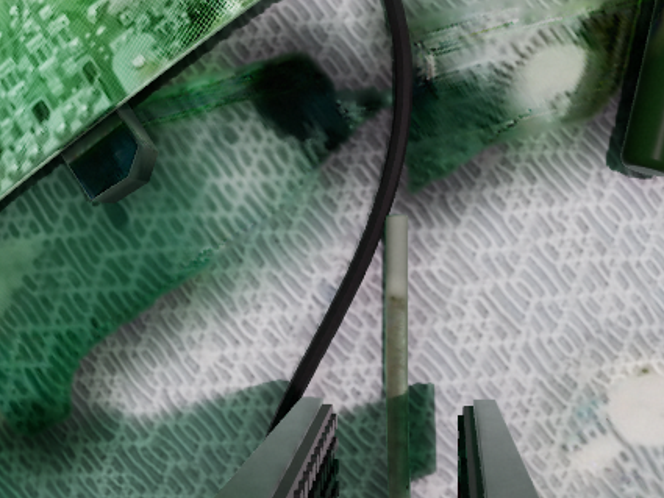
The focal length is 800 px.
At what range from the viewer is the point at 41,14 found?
173 millimetres

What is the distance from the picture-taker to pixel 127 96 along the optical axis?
0.170 metres

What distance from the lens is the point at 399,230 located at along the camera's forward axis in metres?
0.182

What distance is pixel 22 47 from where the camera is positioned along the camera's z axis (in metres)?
0.174

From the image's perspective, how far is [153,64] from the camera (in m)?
0.169

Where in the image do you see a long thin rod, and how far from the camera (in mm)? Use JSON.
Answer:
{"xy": [392, 224], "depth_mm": 182}
